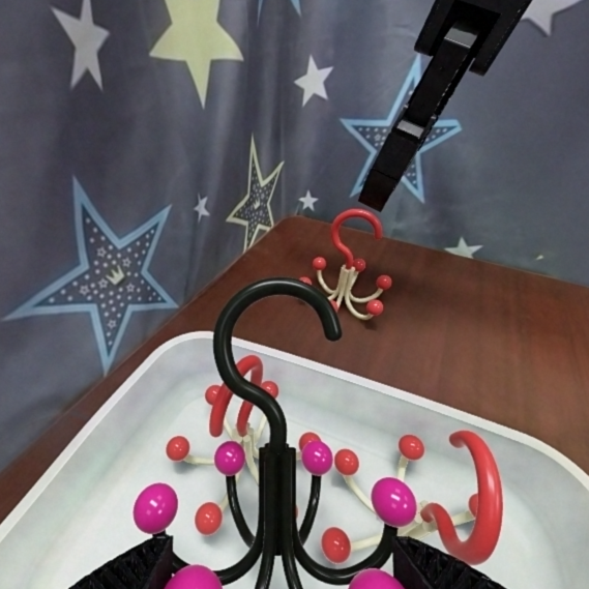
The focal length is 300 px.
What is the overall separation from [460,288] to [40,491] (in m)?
0.538

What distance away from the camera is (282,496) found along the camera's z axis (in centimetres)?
12.3

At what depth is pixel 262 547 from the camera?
0.125m

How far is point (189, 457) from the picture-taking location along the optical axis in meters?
0.241

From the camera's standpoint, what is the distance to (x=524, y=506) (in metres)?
0.245

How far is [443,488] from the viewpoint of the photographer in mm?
260

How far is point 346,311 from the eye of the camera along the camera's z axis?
1.402 ft

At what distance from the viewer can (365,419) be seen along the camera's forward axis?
27.9 cm

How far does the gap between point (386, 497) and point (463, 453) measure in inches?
6.52

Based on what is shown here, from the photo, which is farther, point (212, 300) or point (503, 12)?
point (212, 300)

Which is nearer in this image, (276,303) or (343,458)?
(343,458)

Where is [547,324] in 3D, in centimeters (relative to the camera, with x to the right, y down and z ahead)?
(32.8, 4.4, 43.5)

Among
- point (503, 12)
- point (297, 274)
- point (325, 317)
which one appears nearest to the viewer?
point (325, 317)

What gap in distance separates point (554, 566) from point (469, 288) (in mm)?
342

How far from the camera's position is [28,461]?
238 mm

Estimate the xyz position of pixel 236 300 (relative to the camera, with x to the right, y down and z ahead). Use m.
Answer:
(-0.028, 0.004, 0.133)

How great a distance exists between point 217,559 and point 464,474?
213 millimetres
